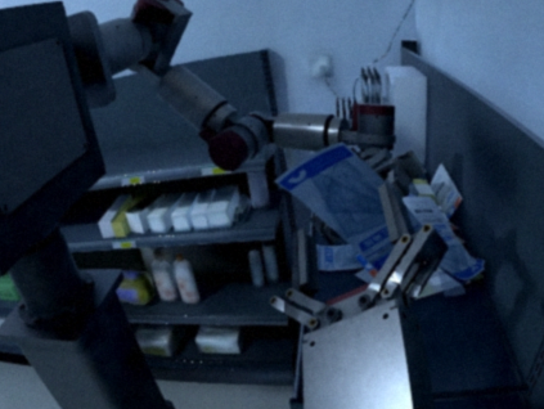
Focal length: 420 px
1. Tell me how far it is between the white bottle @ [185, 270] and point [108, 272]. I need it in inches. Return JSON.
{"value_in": 38.4}
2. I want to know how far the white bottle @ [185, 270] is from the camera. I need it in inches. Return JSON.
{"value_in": 62.8}
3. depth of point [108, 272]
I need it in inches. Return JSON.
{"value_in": 25.0}
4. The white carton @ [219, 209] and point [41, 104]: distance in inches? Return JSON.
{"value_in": 38.0}
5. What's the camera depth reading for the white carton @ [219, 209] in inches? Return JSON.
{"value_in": 55.4}
